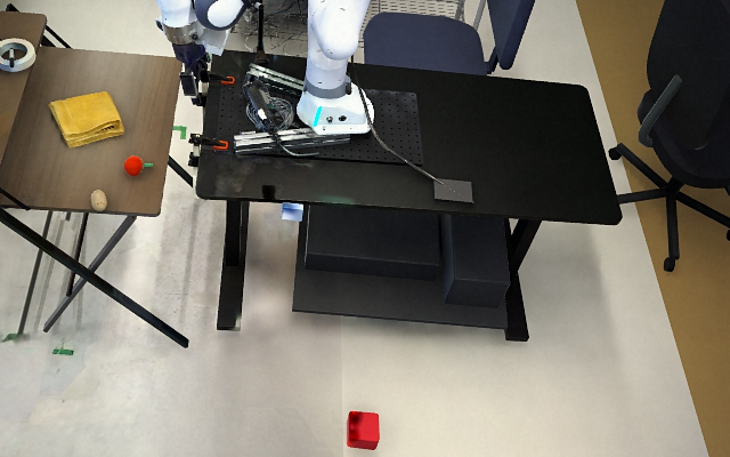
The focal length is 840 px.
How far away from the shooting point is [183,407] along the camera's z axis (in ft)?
8.95

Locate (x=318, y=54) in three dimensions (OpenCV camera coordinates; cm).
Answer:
(-12.3, -46.5, 225.6)

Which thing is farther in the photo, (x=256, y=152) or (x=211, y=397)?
(x=211, y=397)

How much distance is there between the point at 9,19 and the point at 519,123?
61.72 inches

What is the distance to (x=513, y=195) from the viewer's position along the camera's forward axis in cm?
243.5

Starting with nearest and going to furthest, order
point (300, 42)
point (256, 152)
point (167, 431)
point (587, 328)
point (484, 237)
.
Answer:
point (256, 152), point (167, 431), point (484, 237), point (587, 328), point (300, 42)

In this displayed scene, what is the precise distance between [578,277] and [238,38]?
1845 millimetres

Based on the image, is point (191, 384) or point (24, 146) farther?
point (191, 384)

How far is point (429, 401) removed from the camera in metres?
2.85

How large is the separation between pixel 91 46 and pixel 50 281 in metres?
1.23

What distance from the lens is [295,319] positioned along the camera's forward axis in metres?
2.98

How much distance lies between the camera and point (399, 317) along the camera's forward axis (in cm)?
285.4

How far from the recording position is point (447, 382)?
2.91m

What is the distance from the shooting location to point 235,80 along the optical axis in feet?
8.37

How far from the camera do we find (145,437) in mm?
2650

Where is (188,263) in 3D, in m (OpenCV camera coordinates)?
(-0.640, 0.126, 3.066)

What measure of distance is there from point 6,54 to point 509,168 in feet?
4.90
